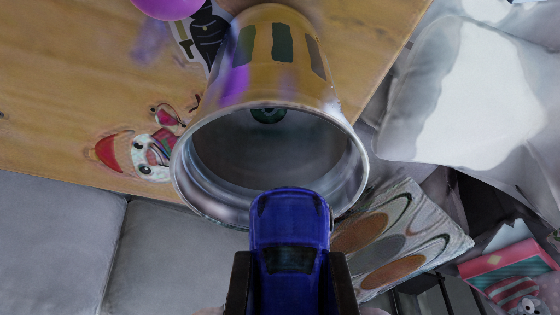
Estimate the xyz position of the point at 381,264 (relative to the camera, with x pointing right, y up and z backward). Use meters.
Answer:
(0.315, -0.332, -1.180)

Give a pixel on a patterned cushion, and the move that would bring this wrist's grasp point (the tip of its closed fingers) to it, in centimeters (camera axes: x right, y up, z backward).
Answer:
[402, 217], offset (35.5, -13.2, -96.2)

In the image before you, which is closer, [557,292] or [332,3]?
[332,3]

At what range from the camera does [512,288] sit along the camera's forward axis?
1244 mm

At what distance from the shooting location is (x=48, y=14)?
251mm

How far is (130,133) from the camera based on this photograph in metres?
0.328

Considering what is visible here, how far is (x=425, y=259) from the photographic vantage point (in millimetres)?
1137

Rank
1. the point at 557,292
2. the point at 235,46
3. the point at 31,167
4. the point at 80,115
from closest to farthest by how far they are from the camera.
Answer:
the point at 235,46
the point at 80,115
the point at 31,167
the point at 557,292

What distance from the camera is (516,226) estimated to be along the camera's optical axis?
116.0cm

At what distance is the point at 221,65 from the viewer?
20.2 cm

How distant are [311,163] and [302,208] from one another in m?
0.089

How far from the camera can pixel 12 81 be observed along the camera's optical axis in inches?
11.36

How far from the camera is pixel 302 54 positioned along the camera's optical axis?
200 mm

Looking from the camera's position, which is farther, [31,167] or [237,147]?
[31,167]

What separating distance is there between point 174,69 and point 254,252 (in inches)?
7.23

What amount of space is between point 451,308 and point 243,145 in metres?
1.724

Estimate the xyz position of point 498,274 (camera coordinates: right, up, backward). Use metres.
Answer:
(0.725, -0.387, -1.266)

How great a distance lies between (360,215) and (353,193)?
40.53 inches

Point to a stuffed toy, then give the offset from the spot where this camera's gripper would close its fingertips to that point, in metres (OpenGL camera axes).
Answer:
(506,296), offset (0.739, -0.409, -1.096)
